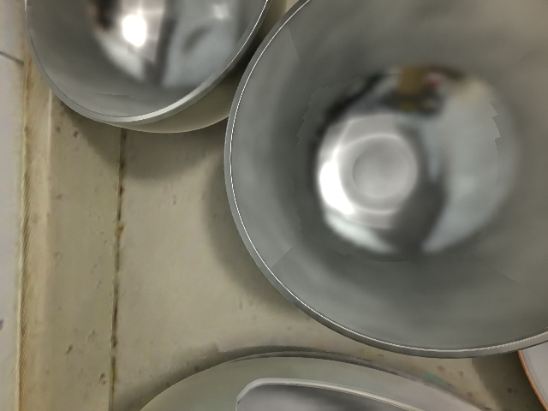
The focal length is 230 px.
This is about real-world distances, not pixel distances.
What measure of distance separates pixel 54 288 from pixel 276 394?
12.4cm

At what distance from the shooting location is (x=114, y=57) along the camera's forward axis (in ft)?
0.41

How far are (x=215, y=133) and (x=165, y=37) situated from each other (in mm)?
61

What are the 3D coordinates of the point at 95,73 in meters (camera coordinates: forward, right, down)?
(0.115, -0.089, -0.066)

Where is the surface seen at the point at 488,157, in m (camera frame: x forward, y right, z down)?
(0.090, 0.083, -0.018)

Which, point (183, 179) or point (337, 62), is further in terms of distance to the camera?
point (183, 179)

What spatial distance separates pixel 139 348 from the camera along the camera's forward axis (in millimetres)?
150

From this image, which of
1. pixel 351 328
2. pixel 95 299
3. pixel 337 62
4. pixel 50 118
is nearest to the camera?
pixel 351 328

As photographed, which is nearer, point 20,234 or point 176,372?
point 20,234

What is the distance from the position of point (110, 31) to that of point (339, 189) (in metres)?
0.14

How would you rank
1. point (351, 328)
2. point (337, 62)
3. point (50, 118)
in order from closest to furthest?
point (351, 328) < point (337, 62) < point (50, 118)

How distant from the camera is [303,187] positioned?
0.11 meters

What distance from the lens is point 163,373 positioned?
0.478ft

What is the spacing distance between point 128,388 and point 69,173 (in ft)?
0.46

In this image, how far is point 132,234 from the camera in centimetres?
15.0

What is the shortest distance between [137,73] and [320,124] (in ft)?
0.35

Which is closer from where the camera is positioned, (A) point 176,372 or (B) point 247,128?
(B) point 247,128

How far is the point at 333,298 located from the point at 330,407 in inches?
2.47

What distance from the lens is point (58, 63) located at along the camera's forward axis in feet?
0.34

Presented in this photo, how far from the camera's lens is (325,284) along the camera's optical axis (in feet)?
0.28

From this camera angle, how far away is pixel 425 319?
7.4 cm

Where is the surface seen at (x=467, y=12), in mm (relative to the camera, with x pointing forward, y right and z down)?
(74, 61, -61)

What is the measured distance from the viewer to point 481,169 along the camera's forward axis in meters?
0.09
